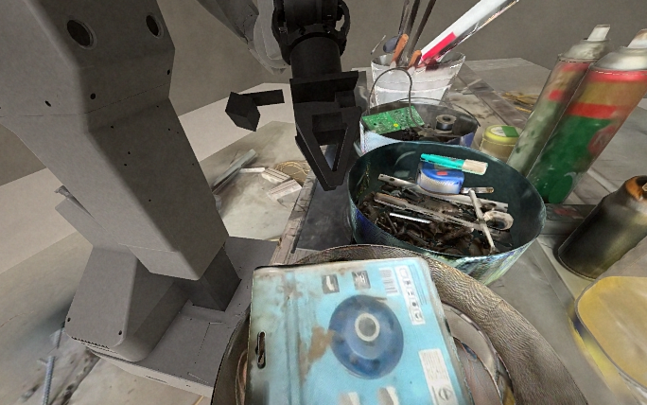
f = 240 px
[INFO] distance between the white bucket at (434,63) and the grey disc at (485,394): 75.9 cm
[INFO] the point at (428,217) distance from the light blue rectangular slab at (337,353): 30.4 cm
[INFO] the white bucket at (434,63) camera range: 69.6 cm
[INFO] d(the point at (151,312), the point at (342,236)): 61.3 cm
